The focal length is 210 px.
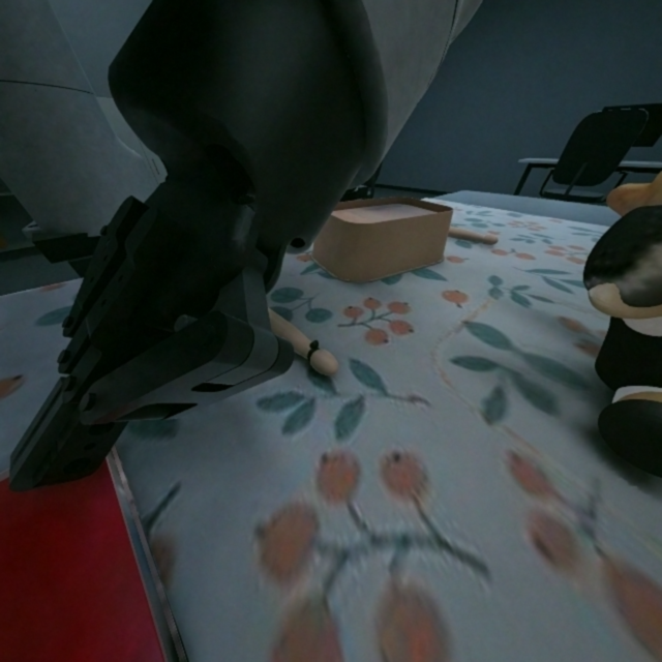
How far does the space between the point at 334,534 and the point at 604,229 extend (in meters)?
0.649

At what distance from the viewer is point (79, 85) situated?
0.242 metres

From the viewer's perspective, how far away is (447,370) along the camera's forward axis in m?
0.143

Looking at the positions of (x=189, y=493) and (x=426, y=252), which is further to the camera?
(x=426, y=252)

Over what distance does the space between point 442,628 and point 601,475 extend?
0.099 m

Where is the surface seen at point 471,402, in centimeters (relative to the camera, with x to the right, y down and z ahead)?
(8.2, 4.2, 12.5)

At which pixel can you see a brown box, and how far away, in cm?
(348,254), 22.0 cm

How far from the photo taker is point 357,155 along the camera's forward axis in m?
0.082

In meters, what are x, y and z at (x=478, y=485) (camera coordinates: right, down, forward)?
(0.066, 0.069, 0.095)

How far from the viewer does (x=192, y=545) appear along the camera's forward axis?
8.0 centimetres

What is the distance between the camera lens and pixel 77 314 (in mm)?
87

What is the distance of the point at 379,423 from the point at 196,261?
11.0 cm

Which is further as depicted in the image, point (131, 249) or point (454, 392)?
point (454, 392)

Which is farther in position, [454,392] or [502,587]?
[454,392]

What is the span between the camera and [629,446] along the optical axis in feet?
0.310

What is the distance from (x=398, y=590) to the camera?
7.2cm

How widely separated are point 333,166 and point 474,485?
0.142 metres

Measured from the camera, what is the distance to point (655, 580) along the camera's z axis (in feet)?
0.243
